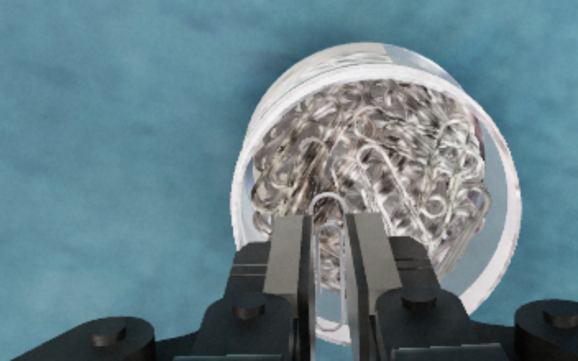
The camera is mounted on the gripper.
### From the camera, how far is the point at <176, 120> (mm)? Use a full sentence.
Looking through the camera, the point at <176, 120> is about 203 millimetres away.

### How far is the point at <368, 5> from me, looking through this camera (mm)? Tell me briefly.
The depth of the point at <368, 5> is 194 millimetres.

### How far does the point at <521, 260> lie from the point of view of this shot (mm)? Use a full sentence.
The distance from the camera to the point at <521, 260> is 212 millimetres.

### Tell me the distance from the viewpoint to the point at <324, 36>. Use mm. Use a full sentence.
The image puts the point at <324, 36> at a depth of 196 millimetres.

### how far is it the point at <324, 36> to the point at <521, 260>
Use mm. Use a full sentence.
A string stretched from the point at <324, 36> to the point at <521, 260> would measure 76 millimetres.

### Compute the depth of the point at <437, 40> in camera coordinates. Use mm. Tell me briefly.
The point at <437, 40> is at a depth of 196 millimetres.

